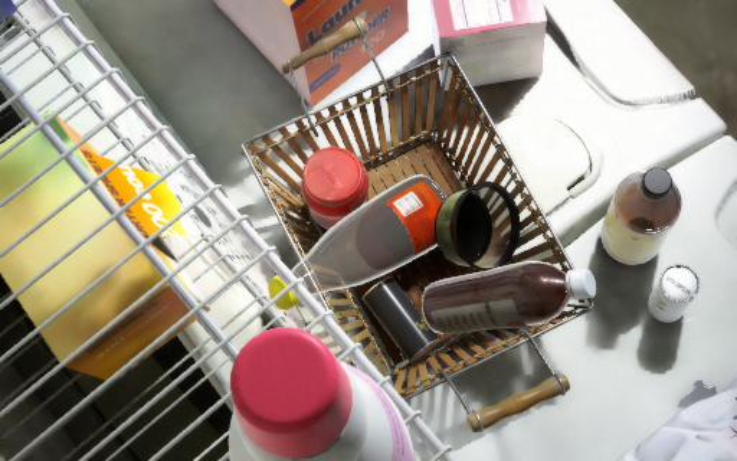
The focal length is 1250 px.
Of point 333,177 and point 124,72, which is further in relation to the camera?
point 124,72

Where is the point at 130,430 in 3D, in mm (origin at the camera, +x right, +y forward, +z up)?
(-433, 2278, -362)

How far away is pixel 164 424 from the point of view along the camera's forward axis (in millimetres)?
2278

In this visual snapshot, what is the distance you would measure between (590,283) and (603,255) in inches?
5.66

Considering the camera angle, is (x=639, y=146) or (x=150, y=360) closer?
(x=639, y=146)

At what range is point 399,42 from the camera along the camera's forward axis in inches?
59.61

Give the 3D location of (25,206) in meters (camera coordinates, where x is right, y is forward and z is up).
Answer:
(-0.274, 1.002, 0.019)

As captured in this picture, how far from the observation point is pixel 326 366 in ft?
1.519

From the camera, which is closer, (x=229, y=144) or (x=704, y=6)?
(x=229, y=144)

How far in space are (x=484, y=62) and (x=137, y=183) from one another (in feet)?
1.708

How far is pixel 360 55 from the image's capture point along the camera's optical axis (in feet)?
4.829

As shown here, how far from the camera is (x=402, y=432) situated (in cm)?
60.4

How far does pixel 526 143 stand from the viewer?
1453mm

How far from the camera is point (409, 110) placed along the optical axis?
4.873ft

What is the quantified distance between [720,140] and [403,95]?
416 millimetres

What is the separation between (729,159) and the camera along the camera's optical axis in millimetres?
1517

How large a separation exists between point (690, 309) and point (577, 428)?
7.34 inches
